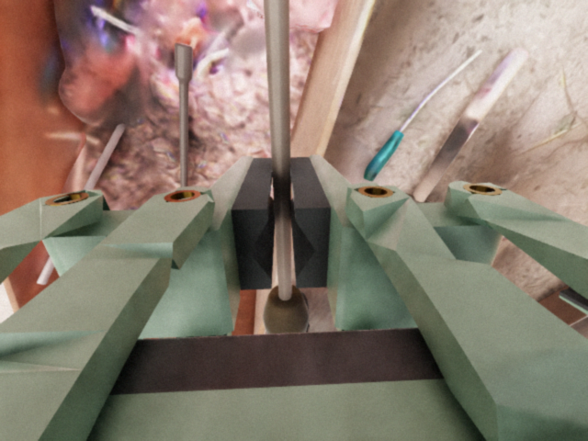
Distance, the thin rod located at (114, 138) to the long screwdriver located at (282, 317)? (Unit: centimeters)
approx. 31.5 cm
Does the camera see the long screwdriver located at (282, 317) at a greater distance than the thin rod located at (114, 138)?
nope
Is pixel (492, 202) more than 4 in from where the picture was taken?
nope
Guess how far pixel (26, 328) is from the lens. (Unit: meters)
approx. 0.020 m
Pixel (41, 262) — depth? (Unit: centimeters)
approx. 29.7 cm
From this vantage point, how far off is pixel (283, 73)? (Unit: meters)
approx. 0.069 m
